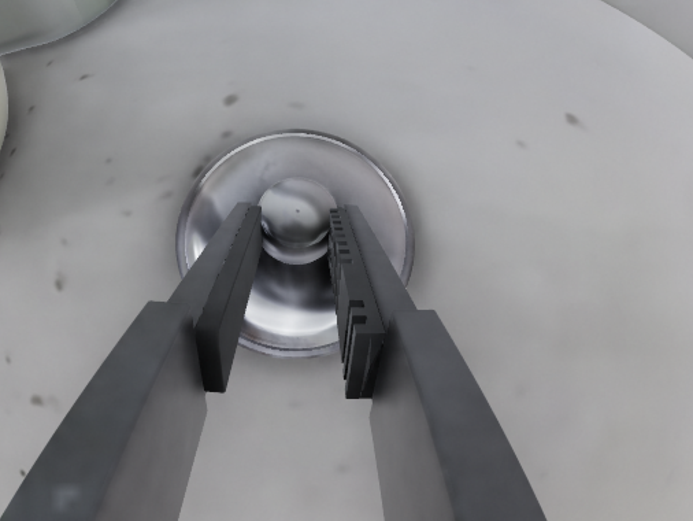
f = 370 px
The point at [123, 274] — depth? Tell me briefly.
=> It's about 0.105 m away.
Find the distance between the point at [281, 140] and the camera. Tell me briefly.
=> It's 0.113 m away.
How far away does the point at [432, 173] sit from the point where this was shot? Tell me briefly.
=> Around 0.129 m.
